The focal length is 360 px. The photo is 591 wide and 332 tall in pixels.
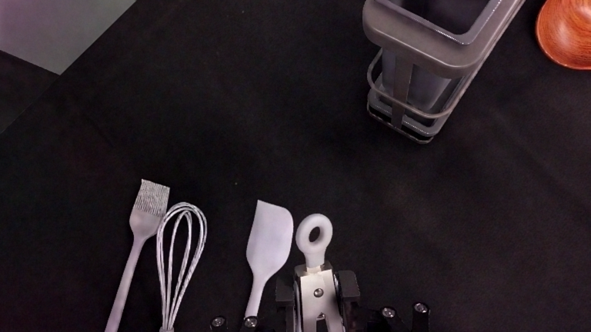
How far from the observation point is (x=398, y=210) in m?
0.310

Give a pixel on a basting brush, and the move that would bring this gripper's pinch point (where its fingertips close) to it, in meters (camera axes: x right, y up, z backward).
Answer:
(151, 198), offset (-0.152, 0.029, -0.177)

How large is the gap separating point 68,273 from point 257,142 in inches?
9.64

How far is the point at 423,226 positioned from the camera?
0.303 m

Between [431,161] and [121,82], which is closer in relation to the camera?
[431,161]

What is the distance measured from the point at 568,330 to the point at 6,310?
21.01 inches

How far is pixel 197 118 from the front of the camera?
366mm

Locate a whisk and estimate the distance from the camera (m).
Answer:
[165, 317], 0.324 m

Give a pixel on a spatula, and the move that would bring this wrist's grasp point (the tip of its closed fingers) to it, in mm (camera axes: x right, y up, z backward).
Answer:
(265, 249), offset (-38, -15, -148)

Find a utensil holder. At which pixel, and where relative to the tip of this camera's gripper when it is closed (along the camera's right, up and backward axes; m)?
(375,19), offset (0.027, 0.130, 0.009)

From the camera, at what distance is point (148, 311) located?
35.2 cm

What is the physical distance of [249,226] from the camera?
0.339 metres

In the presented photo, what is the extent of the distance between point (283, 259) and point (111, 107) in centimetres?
25.1

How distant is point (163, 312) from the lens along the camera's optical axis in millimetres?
325

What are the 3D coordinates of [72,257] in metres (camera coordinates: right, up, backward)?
(-0.235, -0.097, -0.380)

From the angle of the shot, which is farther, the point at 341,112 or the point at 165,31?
the point at 165,31

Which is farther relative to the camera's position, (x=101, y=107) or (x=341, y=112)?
(x=101, y=107)

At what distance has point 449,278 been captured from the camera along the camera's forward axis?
0.963 ft

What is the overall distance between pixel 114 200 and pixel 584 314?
0.427m

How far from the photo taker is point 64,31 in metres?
0.682

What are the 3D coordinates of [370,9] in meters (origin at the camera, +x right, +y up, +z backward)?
(0.036, 0.074, -0.171)
